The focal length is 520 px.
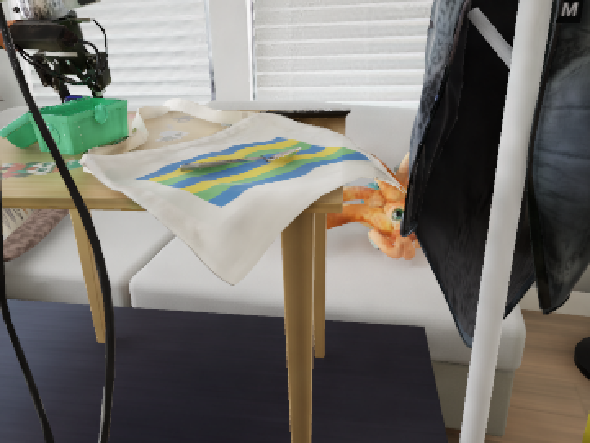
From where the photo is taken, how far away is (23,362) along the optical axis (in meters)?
0.346

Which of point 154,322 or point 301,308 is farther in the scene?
point 154,322

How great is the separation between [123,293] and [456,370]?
3.043ft

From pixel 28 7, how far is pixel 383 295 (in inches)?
40.23

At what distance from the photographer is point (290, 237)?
60.2 cm

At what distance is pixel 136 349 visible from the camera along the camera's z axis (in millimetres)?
1168

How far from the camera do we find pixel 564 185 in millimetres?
746

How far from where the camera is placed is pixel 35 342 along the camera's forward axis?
1188 mm

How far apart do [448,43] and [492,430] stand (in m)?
1.059

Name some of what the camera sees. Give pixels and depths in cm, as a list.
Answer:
- tote bag (237,213): 52.0 cm
- silver spoon (280,156): 65.2 cm

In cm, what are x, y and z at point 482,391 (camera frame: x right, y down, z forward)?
(30.3, 27.6, 89.0)

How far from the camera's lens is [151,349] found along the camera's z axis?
45.98 inches

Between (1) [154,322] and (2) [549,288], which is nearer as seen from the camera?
(2) [549,288]

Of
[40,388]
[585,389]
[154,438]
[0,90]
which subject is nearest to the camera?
[154,438]

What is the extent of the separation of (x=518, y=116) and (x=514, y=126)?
0.014 meters

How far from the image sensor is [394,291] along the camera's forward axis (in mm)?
1394

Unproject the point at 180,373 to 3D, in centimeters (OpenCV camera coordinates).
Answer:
(-24.1, 31.9, 109.2)

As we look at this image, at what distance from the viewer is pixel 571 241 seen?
77.3cm
